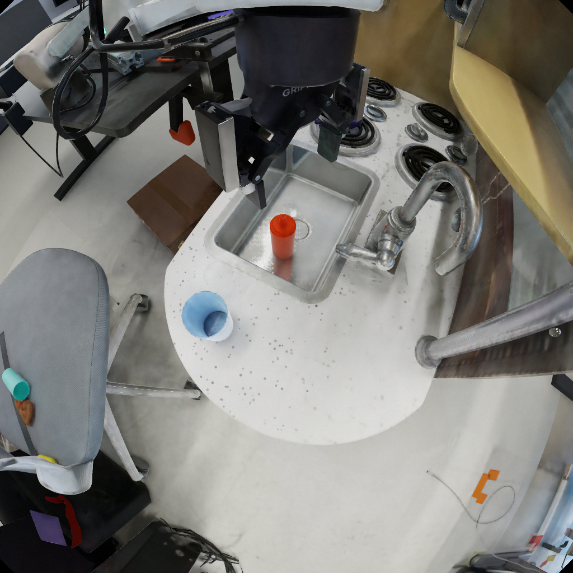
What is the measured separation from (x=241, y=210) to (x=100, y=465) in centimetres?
94.1

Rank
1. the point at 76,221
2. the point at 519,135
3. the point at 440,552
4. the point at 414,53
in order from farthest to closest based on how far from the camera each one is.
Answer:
1. the point at 76,221
2. the point at 440,552
3. the point at 414,53
4. the point at 519,135

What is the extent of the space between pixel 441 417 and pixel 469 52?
101.9 centimetres

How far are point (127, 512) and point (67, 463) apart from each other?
1.192 feet

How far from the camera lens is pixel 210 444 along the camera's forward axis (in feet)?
2.476

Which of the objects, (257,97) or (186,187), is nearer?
(257,97)

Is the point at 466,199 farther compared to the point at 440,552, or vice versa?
the point at 440,552

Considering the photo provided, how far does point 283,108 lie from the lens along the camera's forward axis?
0.506 feet

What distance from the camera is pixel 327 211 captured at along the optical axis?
46.0 cm

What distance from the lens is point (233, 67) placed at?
142.9 cm

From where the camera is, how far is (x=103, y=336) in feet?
1.401

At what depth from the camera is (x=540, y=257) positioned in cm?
15.9

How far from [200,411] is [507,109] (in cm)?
97.0

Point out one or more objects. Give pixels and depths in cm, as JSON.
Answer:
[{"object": "faucet handle", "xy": [387, 258], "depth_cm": 29.9}, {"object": "blue cup", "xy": [207, 322], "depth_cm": 32.2}, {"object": "teal cup", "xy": [17, 390], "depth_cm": 35.4}, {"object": "red sauce bottle", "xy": [285, 248], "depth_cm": 38.2}, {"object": "chair", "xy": [76, 343], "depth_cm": 40.5}]

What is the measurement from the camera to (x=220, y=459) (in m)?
0.739

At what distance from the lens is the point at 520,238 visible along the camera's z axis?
7.79 inches

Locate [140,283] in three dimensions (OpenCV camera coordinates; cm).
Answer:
(-54.8, -0.9, 92.1)

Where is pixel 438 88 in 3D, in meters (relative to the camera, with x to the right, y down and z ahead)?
(0.362, -0.472, 0.456)
